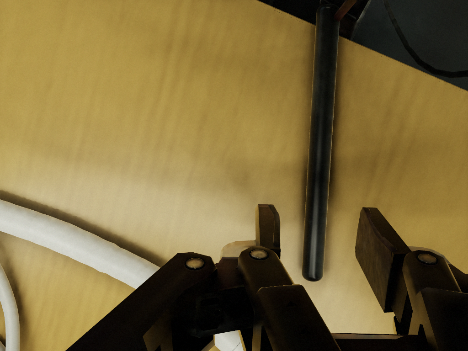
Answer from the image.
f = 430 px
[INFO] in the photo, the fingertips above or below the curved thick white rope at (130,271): above
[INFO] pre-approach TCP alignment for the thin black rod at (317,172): 4 mm to the right; 15 mm up
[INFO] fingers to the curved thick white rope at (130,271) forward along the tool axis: 12 mm
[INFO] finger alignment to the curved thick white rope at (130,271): 80 mm to the left; 29 mm down
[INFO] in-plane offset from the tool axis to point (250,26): 26 mm to the left; 76 mm up
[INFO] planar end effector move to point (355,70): 21 mm to the right; 57 mm up
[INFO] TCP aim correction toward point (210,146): 44 mm to the left; 23 mm up
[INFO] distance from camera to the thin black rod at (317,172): 188 mm
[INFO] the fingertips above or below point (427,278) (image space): above
